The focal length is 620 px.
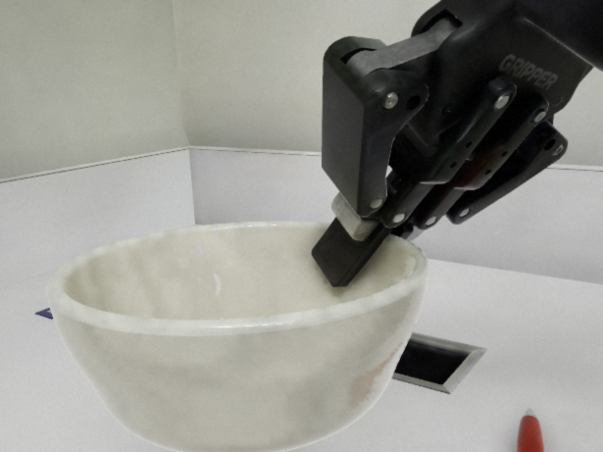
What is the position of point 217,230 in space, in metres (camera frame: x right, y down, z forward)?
(-0.038, 0.002, 0.277)

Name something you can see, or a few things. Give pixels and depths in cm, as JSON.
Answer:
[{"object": "cream bowl", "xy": [317, 356], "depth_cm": 16.6}, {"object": "red pen", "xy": [529, 423], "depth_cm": 32.1}]

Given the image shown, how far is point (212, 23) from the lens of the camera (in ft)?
2.479

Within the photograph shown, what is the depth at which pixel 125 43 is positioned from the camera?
0.732m

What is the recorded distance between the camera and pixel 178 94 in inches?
31.93

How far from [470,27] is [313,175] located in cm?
51.3

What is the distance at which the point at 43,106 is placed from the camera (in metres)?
0.654

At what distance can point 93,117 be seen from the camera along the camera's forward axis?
0.706 m

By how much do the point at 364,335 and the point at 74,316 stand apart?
81 millimetres

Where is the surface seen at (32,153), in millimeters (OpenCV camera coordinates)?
(-281, -76, 646)

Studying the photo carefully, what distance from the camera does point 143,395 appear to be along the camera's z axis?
17.2 centimetres

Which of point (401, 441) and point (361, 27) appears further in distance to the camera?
point (361, 27)

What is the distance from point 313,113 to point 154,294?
0.476 m

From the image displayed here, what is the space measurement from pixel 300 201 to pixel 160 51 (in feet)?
0.879

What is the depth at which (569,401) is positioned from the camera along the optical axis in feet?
1.192

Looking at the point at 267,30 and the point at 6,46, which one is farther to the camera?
the point at 267,30

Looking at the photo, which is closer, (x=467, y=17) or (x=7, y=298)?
(x=467, y=17)

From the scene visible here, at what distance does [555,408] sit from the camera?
0.357 metres
